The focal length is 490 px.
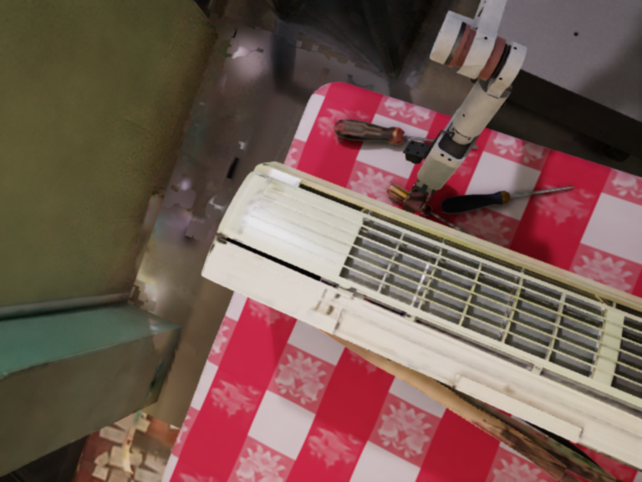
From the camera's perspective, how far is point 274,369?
2.866ft

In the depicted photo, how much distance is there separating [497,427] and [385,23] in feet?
3.316

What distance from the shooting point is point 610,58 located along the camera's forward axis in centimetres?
114.8

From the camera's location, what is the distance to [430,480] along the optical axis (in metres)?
0.813

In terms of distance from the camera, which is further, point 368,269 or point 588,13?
point 588,13

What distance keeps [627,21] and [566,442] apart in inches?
38.42

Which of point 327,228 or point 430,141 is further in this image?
point 430,141

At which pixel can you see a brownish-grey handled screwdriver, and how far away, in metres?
(385, 134), 0.841 metres

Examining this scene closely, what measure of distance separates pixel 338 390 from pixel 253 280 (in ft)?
1.155

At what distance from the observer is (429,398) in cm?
82.2

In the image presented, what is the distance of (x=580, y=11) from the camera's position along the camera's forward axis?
116.7 centimetres

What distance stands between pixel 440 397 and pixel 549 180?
1.298ft

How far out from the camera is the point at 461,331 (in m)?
0.541

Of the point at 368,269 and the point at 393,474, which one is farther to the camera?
the point at 393,474

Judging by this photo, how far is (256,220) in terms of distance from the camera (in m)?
0.603

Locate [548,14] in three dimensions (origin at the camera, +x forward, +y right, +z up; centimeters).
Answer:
(118.0, 54.5, 54.1)

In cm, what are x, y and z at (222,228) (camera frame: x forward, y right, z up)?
(60.8, -12.1, 1.6)

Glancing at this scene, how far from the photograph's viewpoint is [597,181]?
31.42 inches
